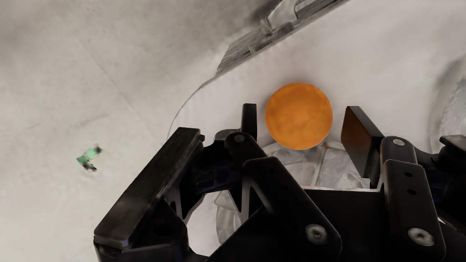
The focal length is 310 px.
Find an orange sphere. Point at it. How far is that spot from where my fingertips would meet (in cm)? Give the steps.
Where the fingertips would meet: pixel (297, 118), depth ~ 17.2 cm
Orange sphere: pixel (296, 106), depth ~ 17.1 cm
Forward = object depth - fingertip depth = 17.1 - 17.2 = -0.1 cm
Right of the fingertips ~ -0.1 cm
Down from the fingertips ~ -0.7 cm
Total distance = sqrt(forward**2 + right**2 + down**2) = sqrt((-0.1)**2 + (-0.1)**2 + (-0.7)**2) = 0.7 cm
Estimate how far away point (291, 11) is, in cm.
29.0
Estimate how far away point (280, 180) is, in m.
0.09
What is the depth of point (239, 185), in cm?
13.0
